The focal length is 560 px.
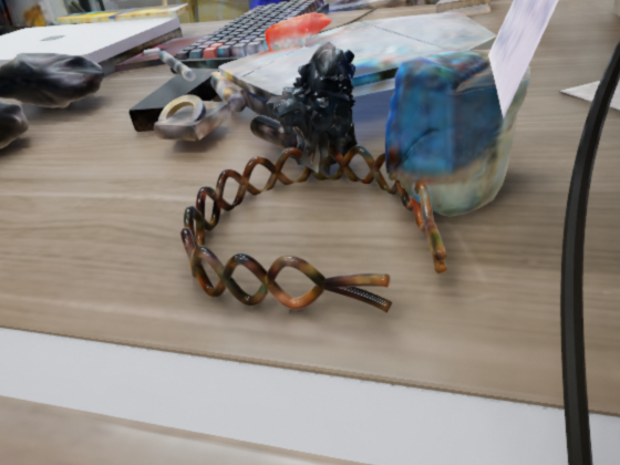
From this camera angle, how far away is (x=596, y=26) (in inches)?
22.91

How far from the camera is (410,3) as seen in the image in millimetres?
852

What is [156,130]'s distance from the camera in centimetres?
42.7

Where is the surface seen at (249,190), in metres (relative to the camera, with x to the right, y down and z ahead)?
(-0.038, -0.026, 0.348)

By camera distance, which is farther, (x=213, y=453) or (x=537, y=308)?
(x=537, y=308)

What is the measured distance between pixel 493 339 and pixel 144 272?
176 mm

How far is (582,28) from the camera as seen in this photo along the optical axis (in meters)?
0.582

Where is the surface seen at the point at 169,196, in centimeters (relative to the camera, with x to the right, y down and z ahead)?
(-9.2, -2.4, 36.8)

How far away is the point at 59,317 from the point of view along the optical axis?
27.0 cm

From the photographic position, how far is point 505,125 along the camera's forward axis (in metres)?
0.267

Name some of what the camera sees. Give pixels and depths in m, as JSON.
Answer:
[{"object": "twisted headband", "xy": [344, 282], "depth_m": 0.228}]

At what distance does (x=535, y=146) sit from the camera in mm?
354

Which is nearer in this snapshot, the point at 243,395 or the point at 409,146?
the point at 243,395

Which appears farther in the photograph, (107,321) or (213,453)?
(107,321)

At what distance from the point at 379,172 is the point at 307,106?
0.058m

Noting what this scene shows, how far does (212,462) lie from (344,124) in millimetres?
245

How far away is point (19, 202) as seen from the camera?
0.395m

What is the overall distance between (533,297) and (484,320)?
0.026 m
